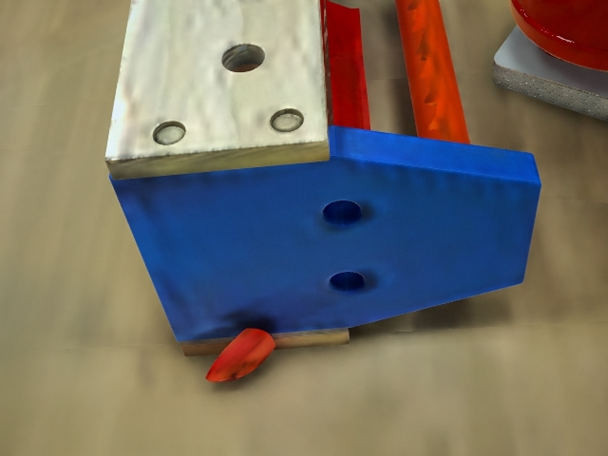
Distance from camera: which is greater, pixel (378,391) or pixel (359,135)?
pixel (378,391)
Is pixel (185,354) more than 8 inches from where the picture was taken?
yes
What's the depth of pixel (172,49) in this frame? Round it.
12 inches
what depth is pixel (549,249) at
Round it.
15 inches
